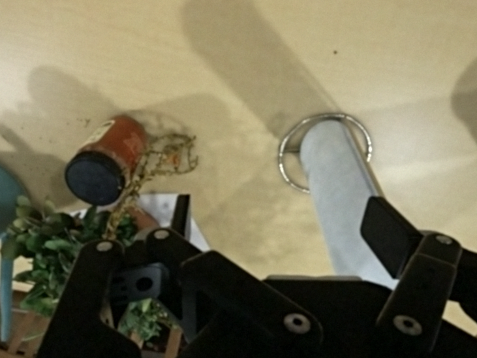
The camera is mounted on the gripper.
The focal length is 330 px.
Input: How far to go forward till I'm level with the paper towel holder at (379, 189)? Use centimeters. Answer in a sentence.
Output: Only counting the approach direction, the paper towel holder at (379, 189) is forward of the fingertip plane by 13.3 centimeters.
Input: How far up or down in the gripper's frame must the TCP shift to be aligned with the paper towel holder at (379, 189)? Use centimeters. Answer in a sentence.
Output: The gripper's vertical error to the paper towel holder at (379, 189), expressed in its own frame, is 5.3 centimeters down.
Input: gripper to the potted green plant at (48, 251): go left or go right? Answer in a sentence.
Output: Measured against the claw, the potted green plant at (48, 251) lies left.
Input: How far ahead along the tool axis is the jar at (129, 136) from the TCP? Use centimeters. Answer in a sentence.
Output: The approach-axis offset between the TCP and the jar at (129, 136) is 30.1 centimeters.
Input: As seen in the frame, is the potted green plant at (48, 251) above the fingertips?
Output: No.
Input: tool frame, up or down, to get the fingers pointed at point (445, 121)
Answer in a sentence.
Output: For pointing at point (445, 121), the required vertical shift in the tool frame is down.
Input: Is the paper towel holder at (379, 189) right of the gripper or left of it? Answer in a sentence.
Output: To grasp the paper towel holder at (379, 189), the jaws have to slide right.
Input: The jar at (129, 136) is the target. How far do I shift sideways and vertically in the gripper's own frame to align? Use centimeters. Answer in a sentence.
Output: Aligning the claw with the jar at (129, 136) in the gripper's frame takes 14.7 centimeters left and 4.6 centimeters down.
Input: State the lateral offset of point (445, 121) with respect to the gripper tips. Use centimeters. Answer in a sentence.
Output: In the left-right direction, point (445, 121) is displaced from the claw by 28.3 centimeters right.
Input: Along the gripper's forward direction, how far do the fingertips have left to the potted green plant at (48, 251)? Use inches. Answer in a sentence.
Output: The along-axis distance from the fingertips to the potted green plant at (48, 251) works out to 9.4 inches.
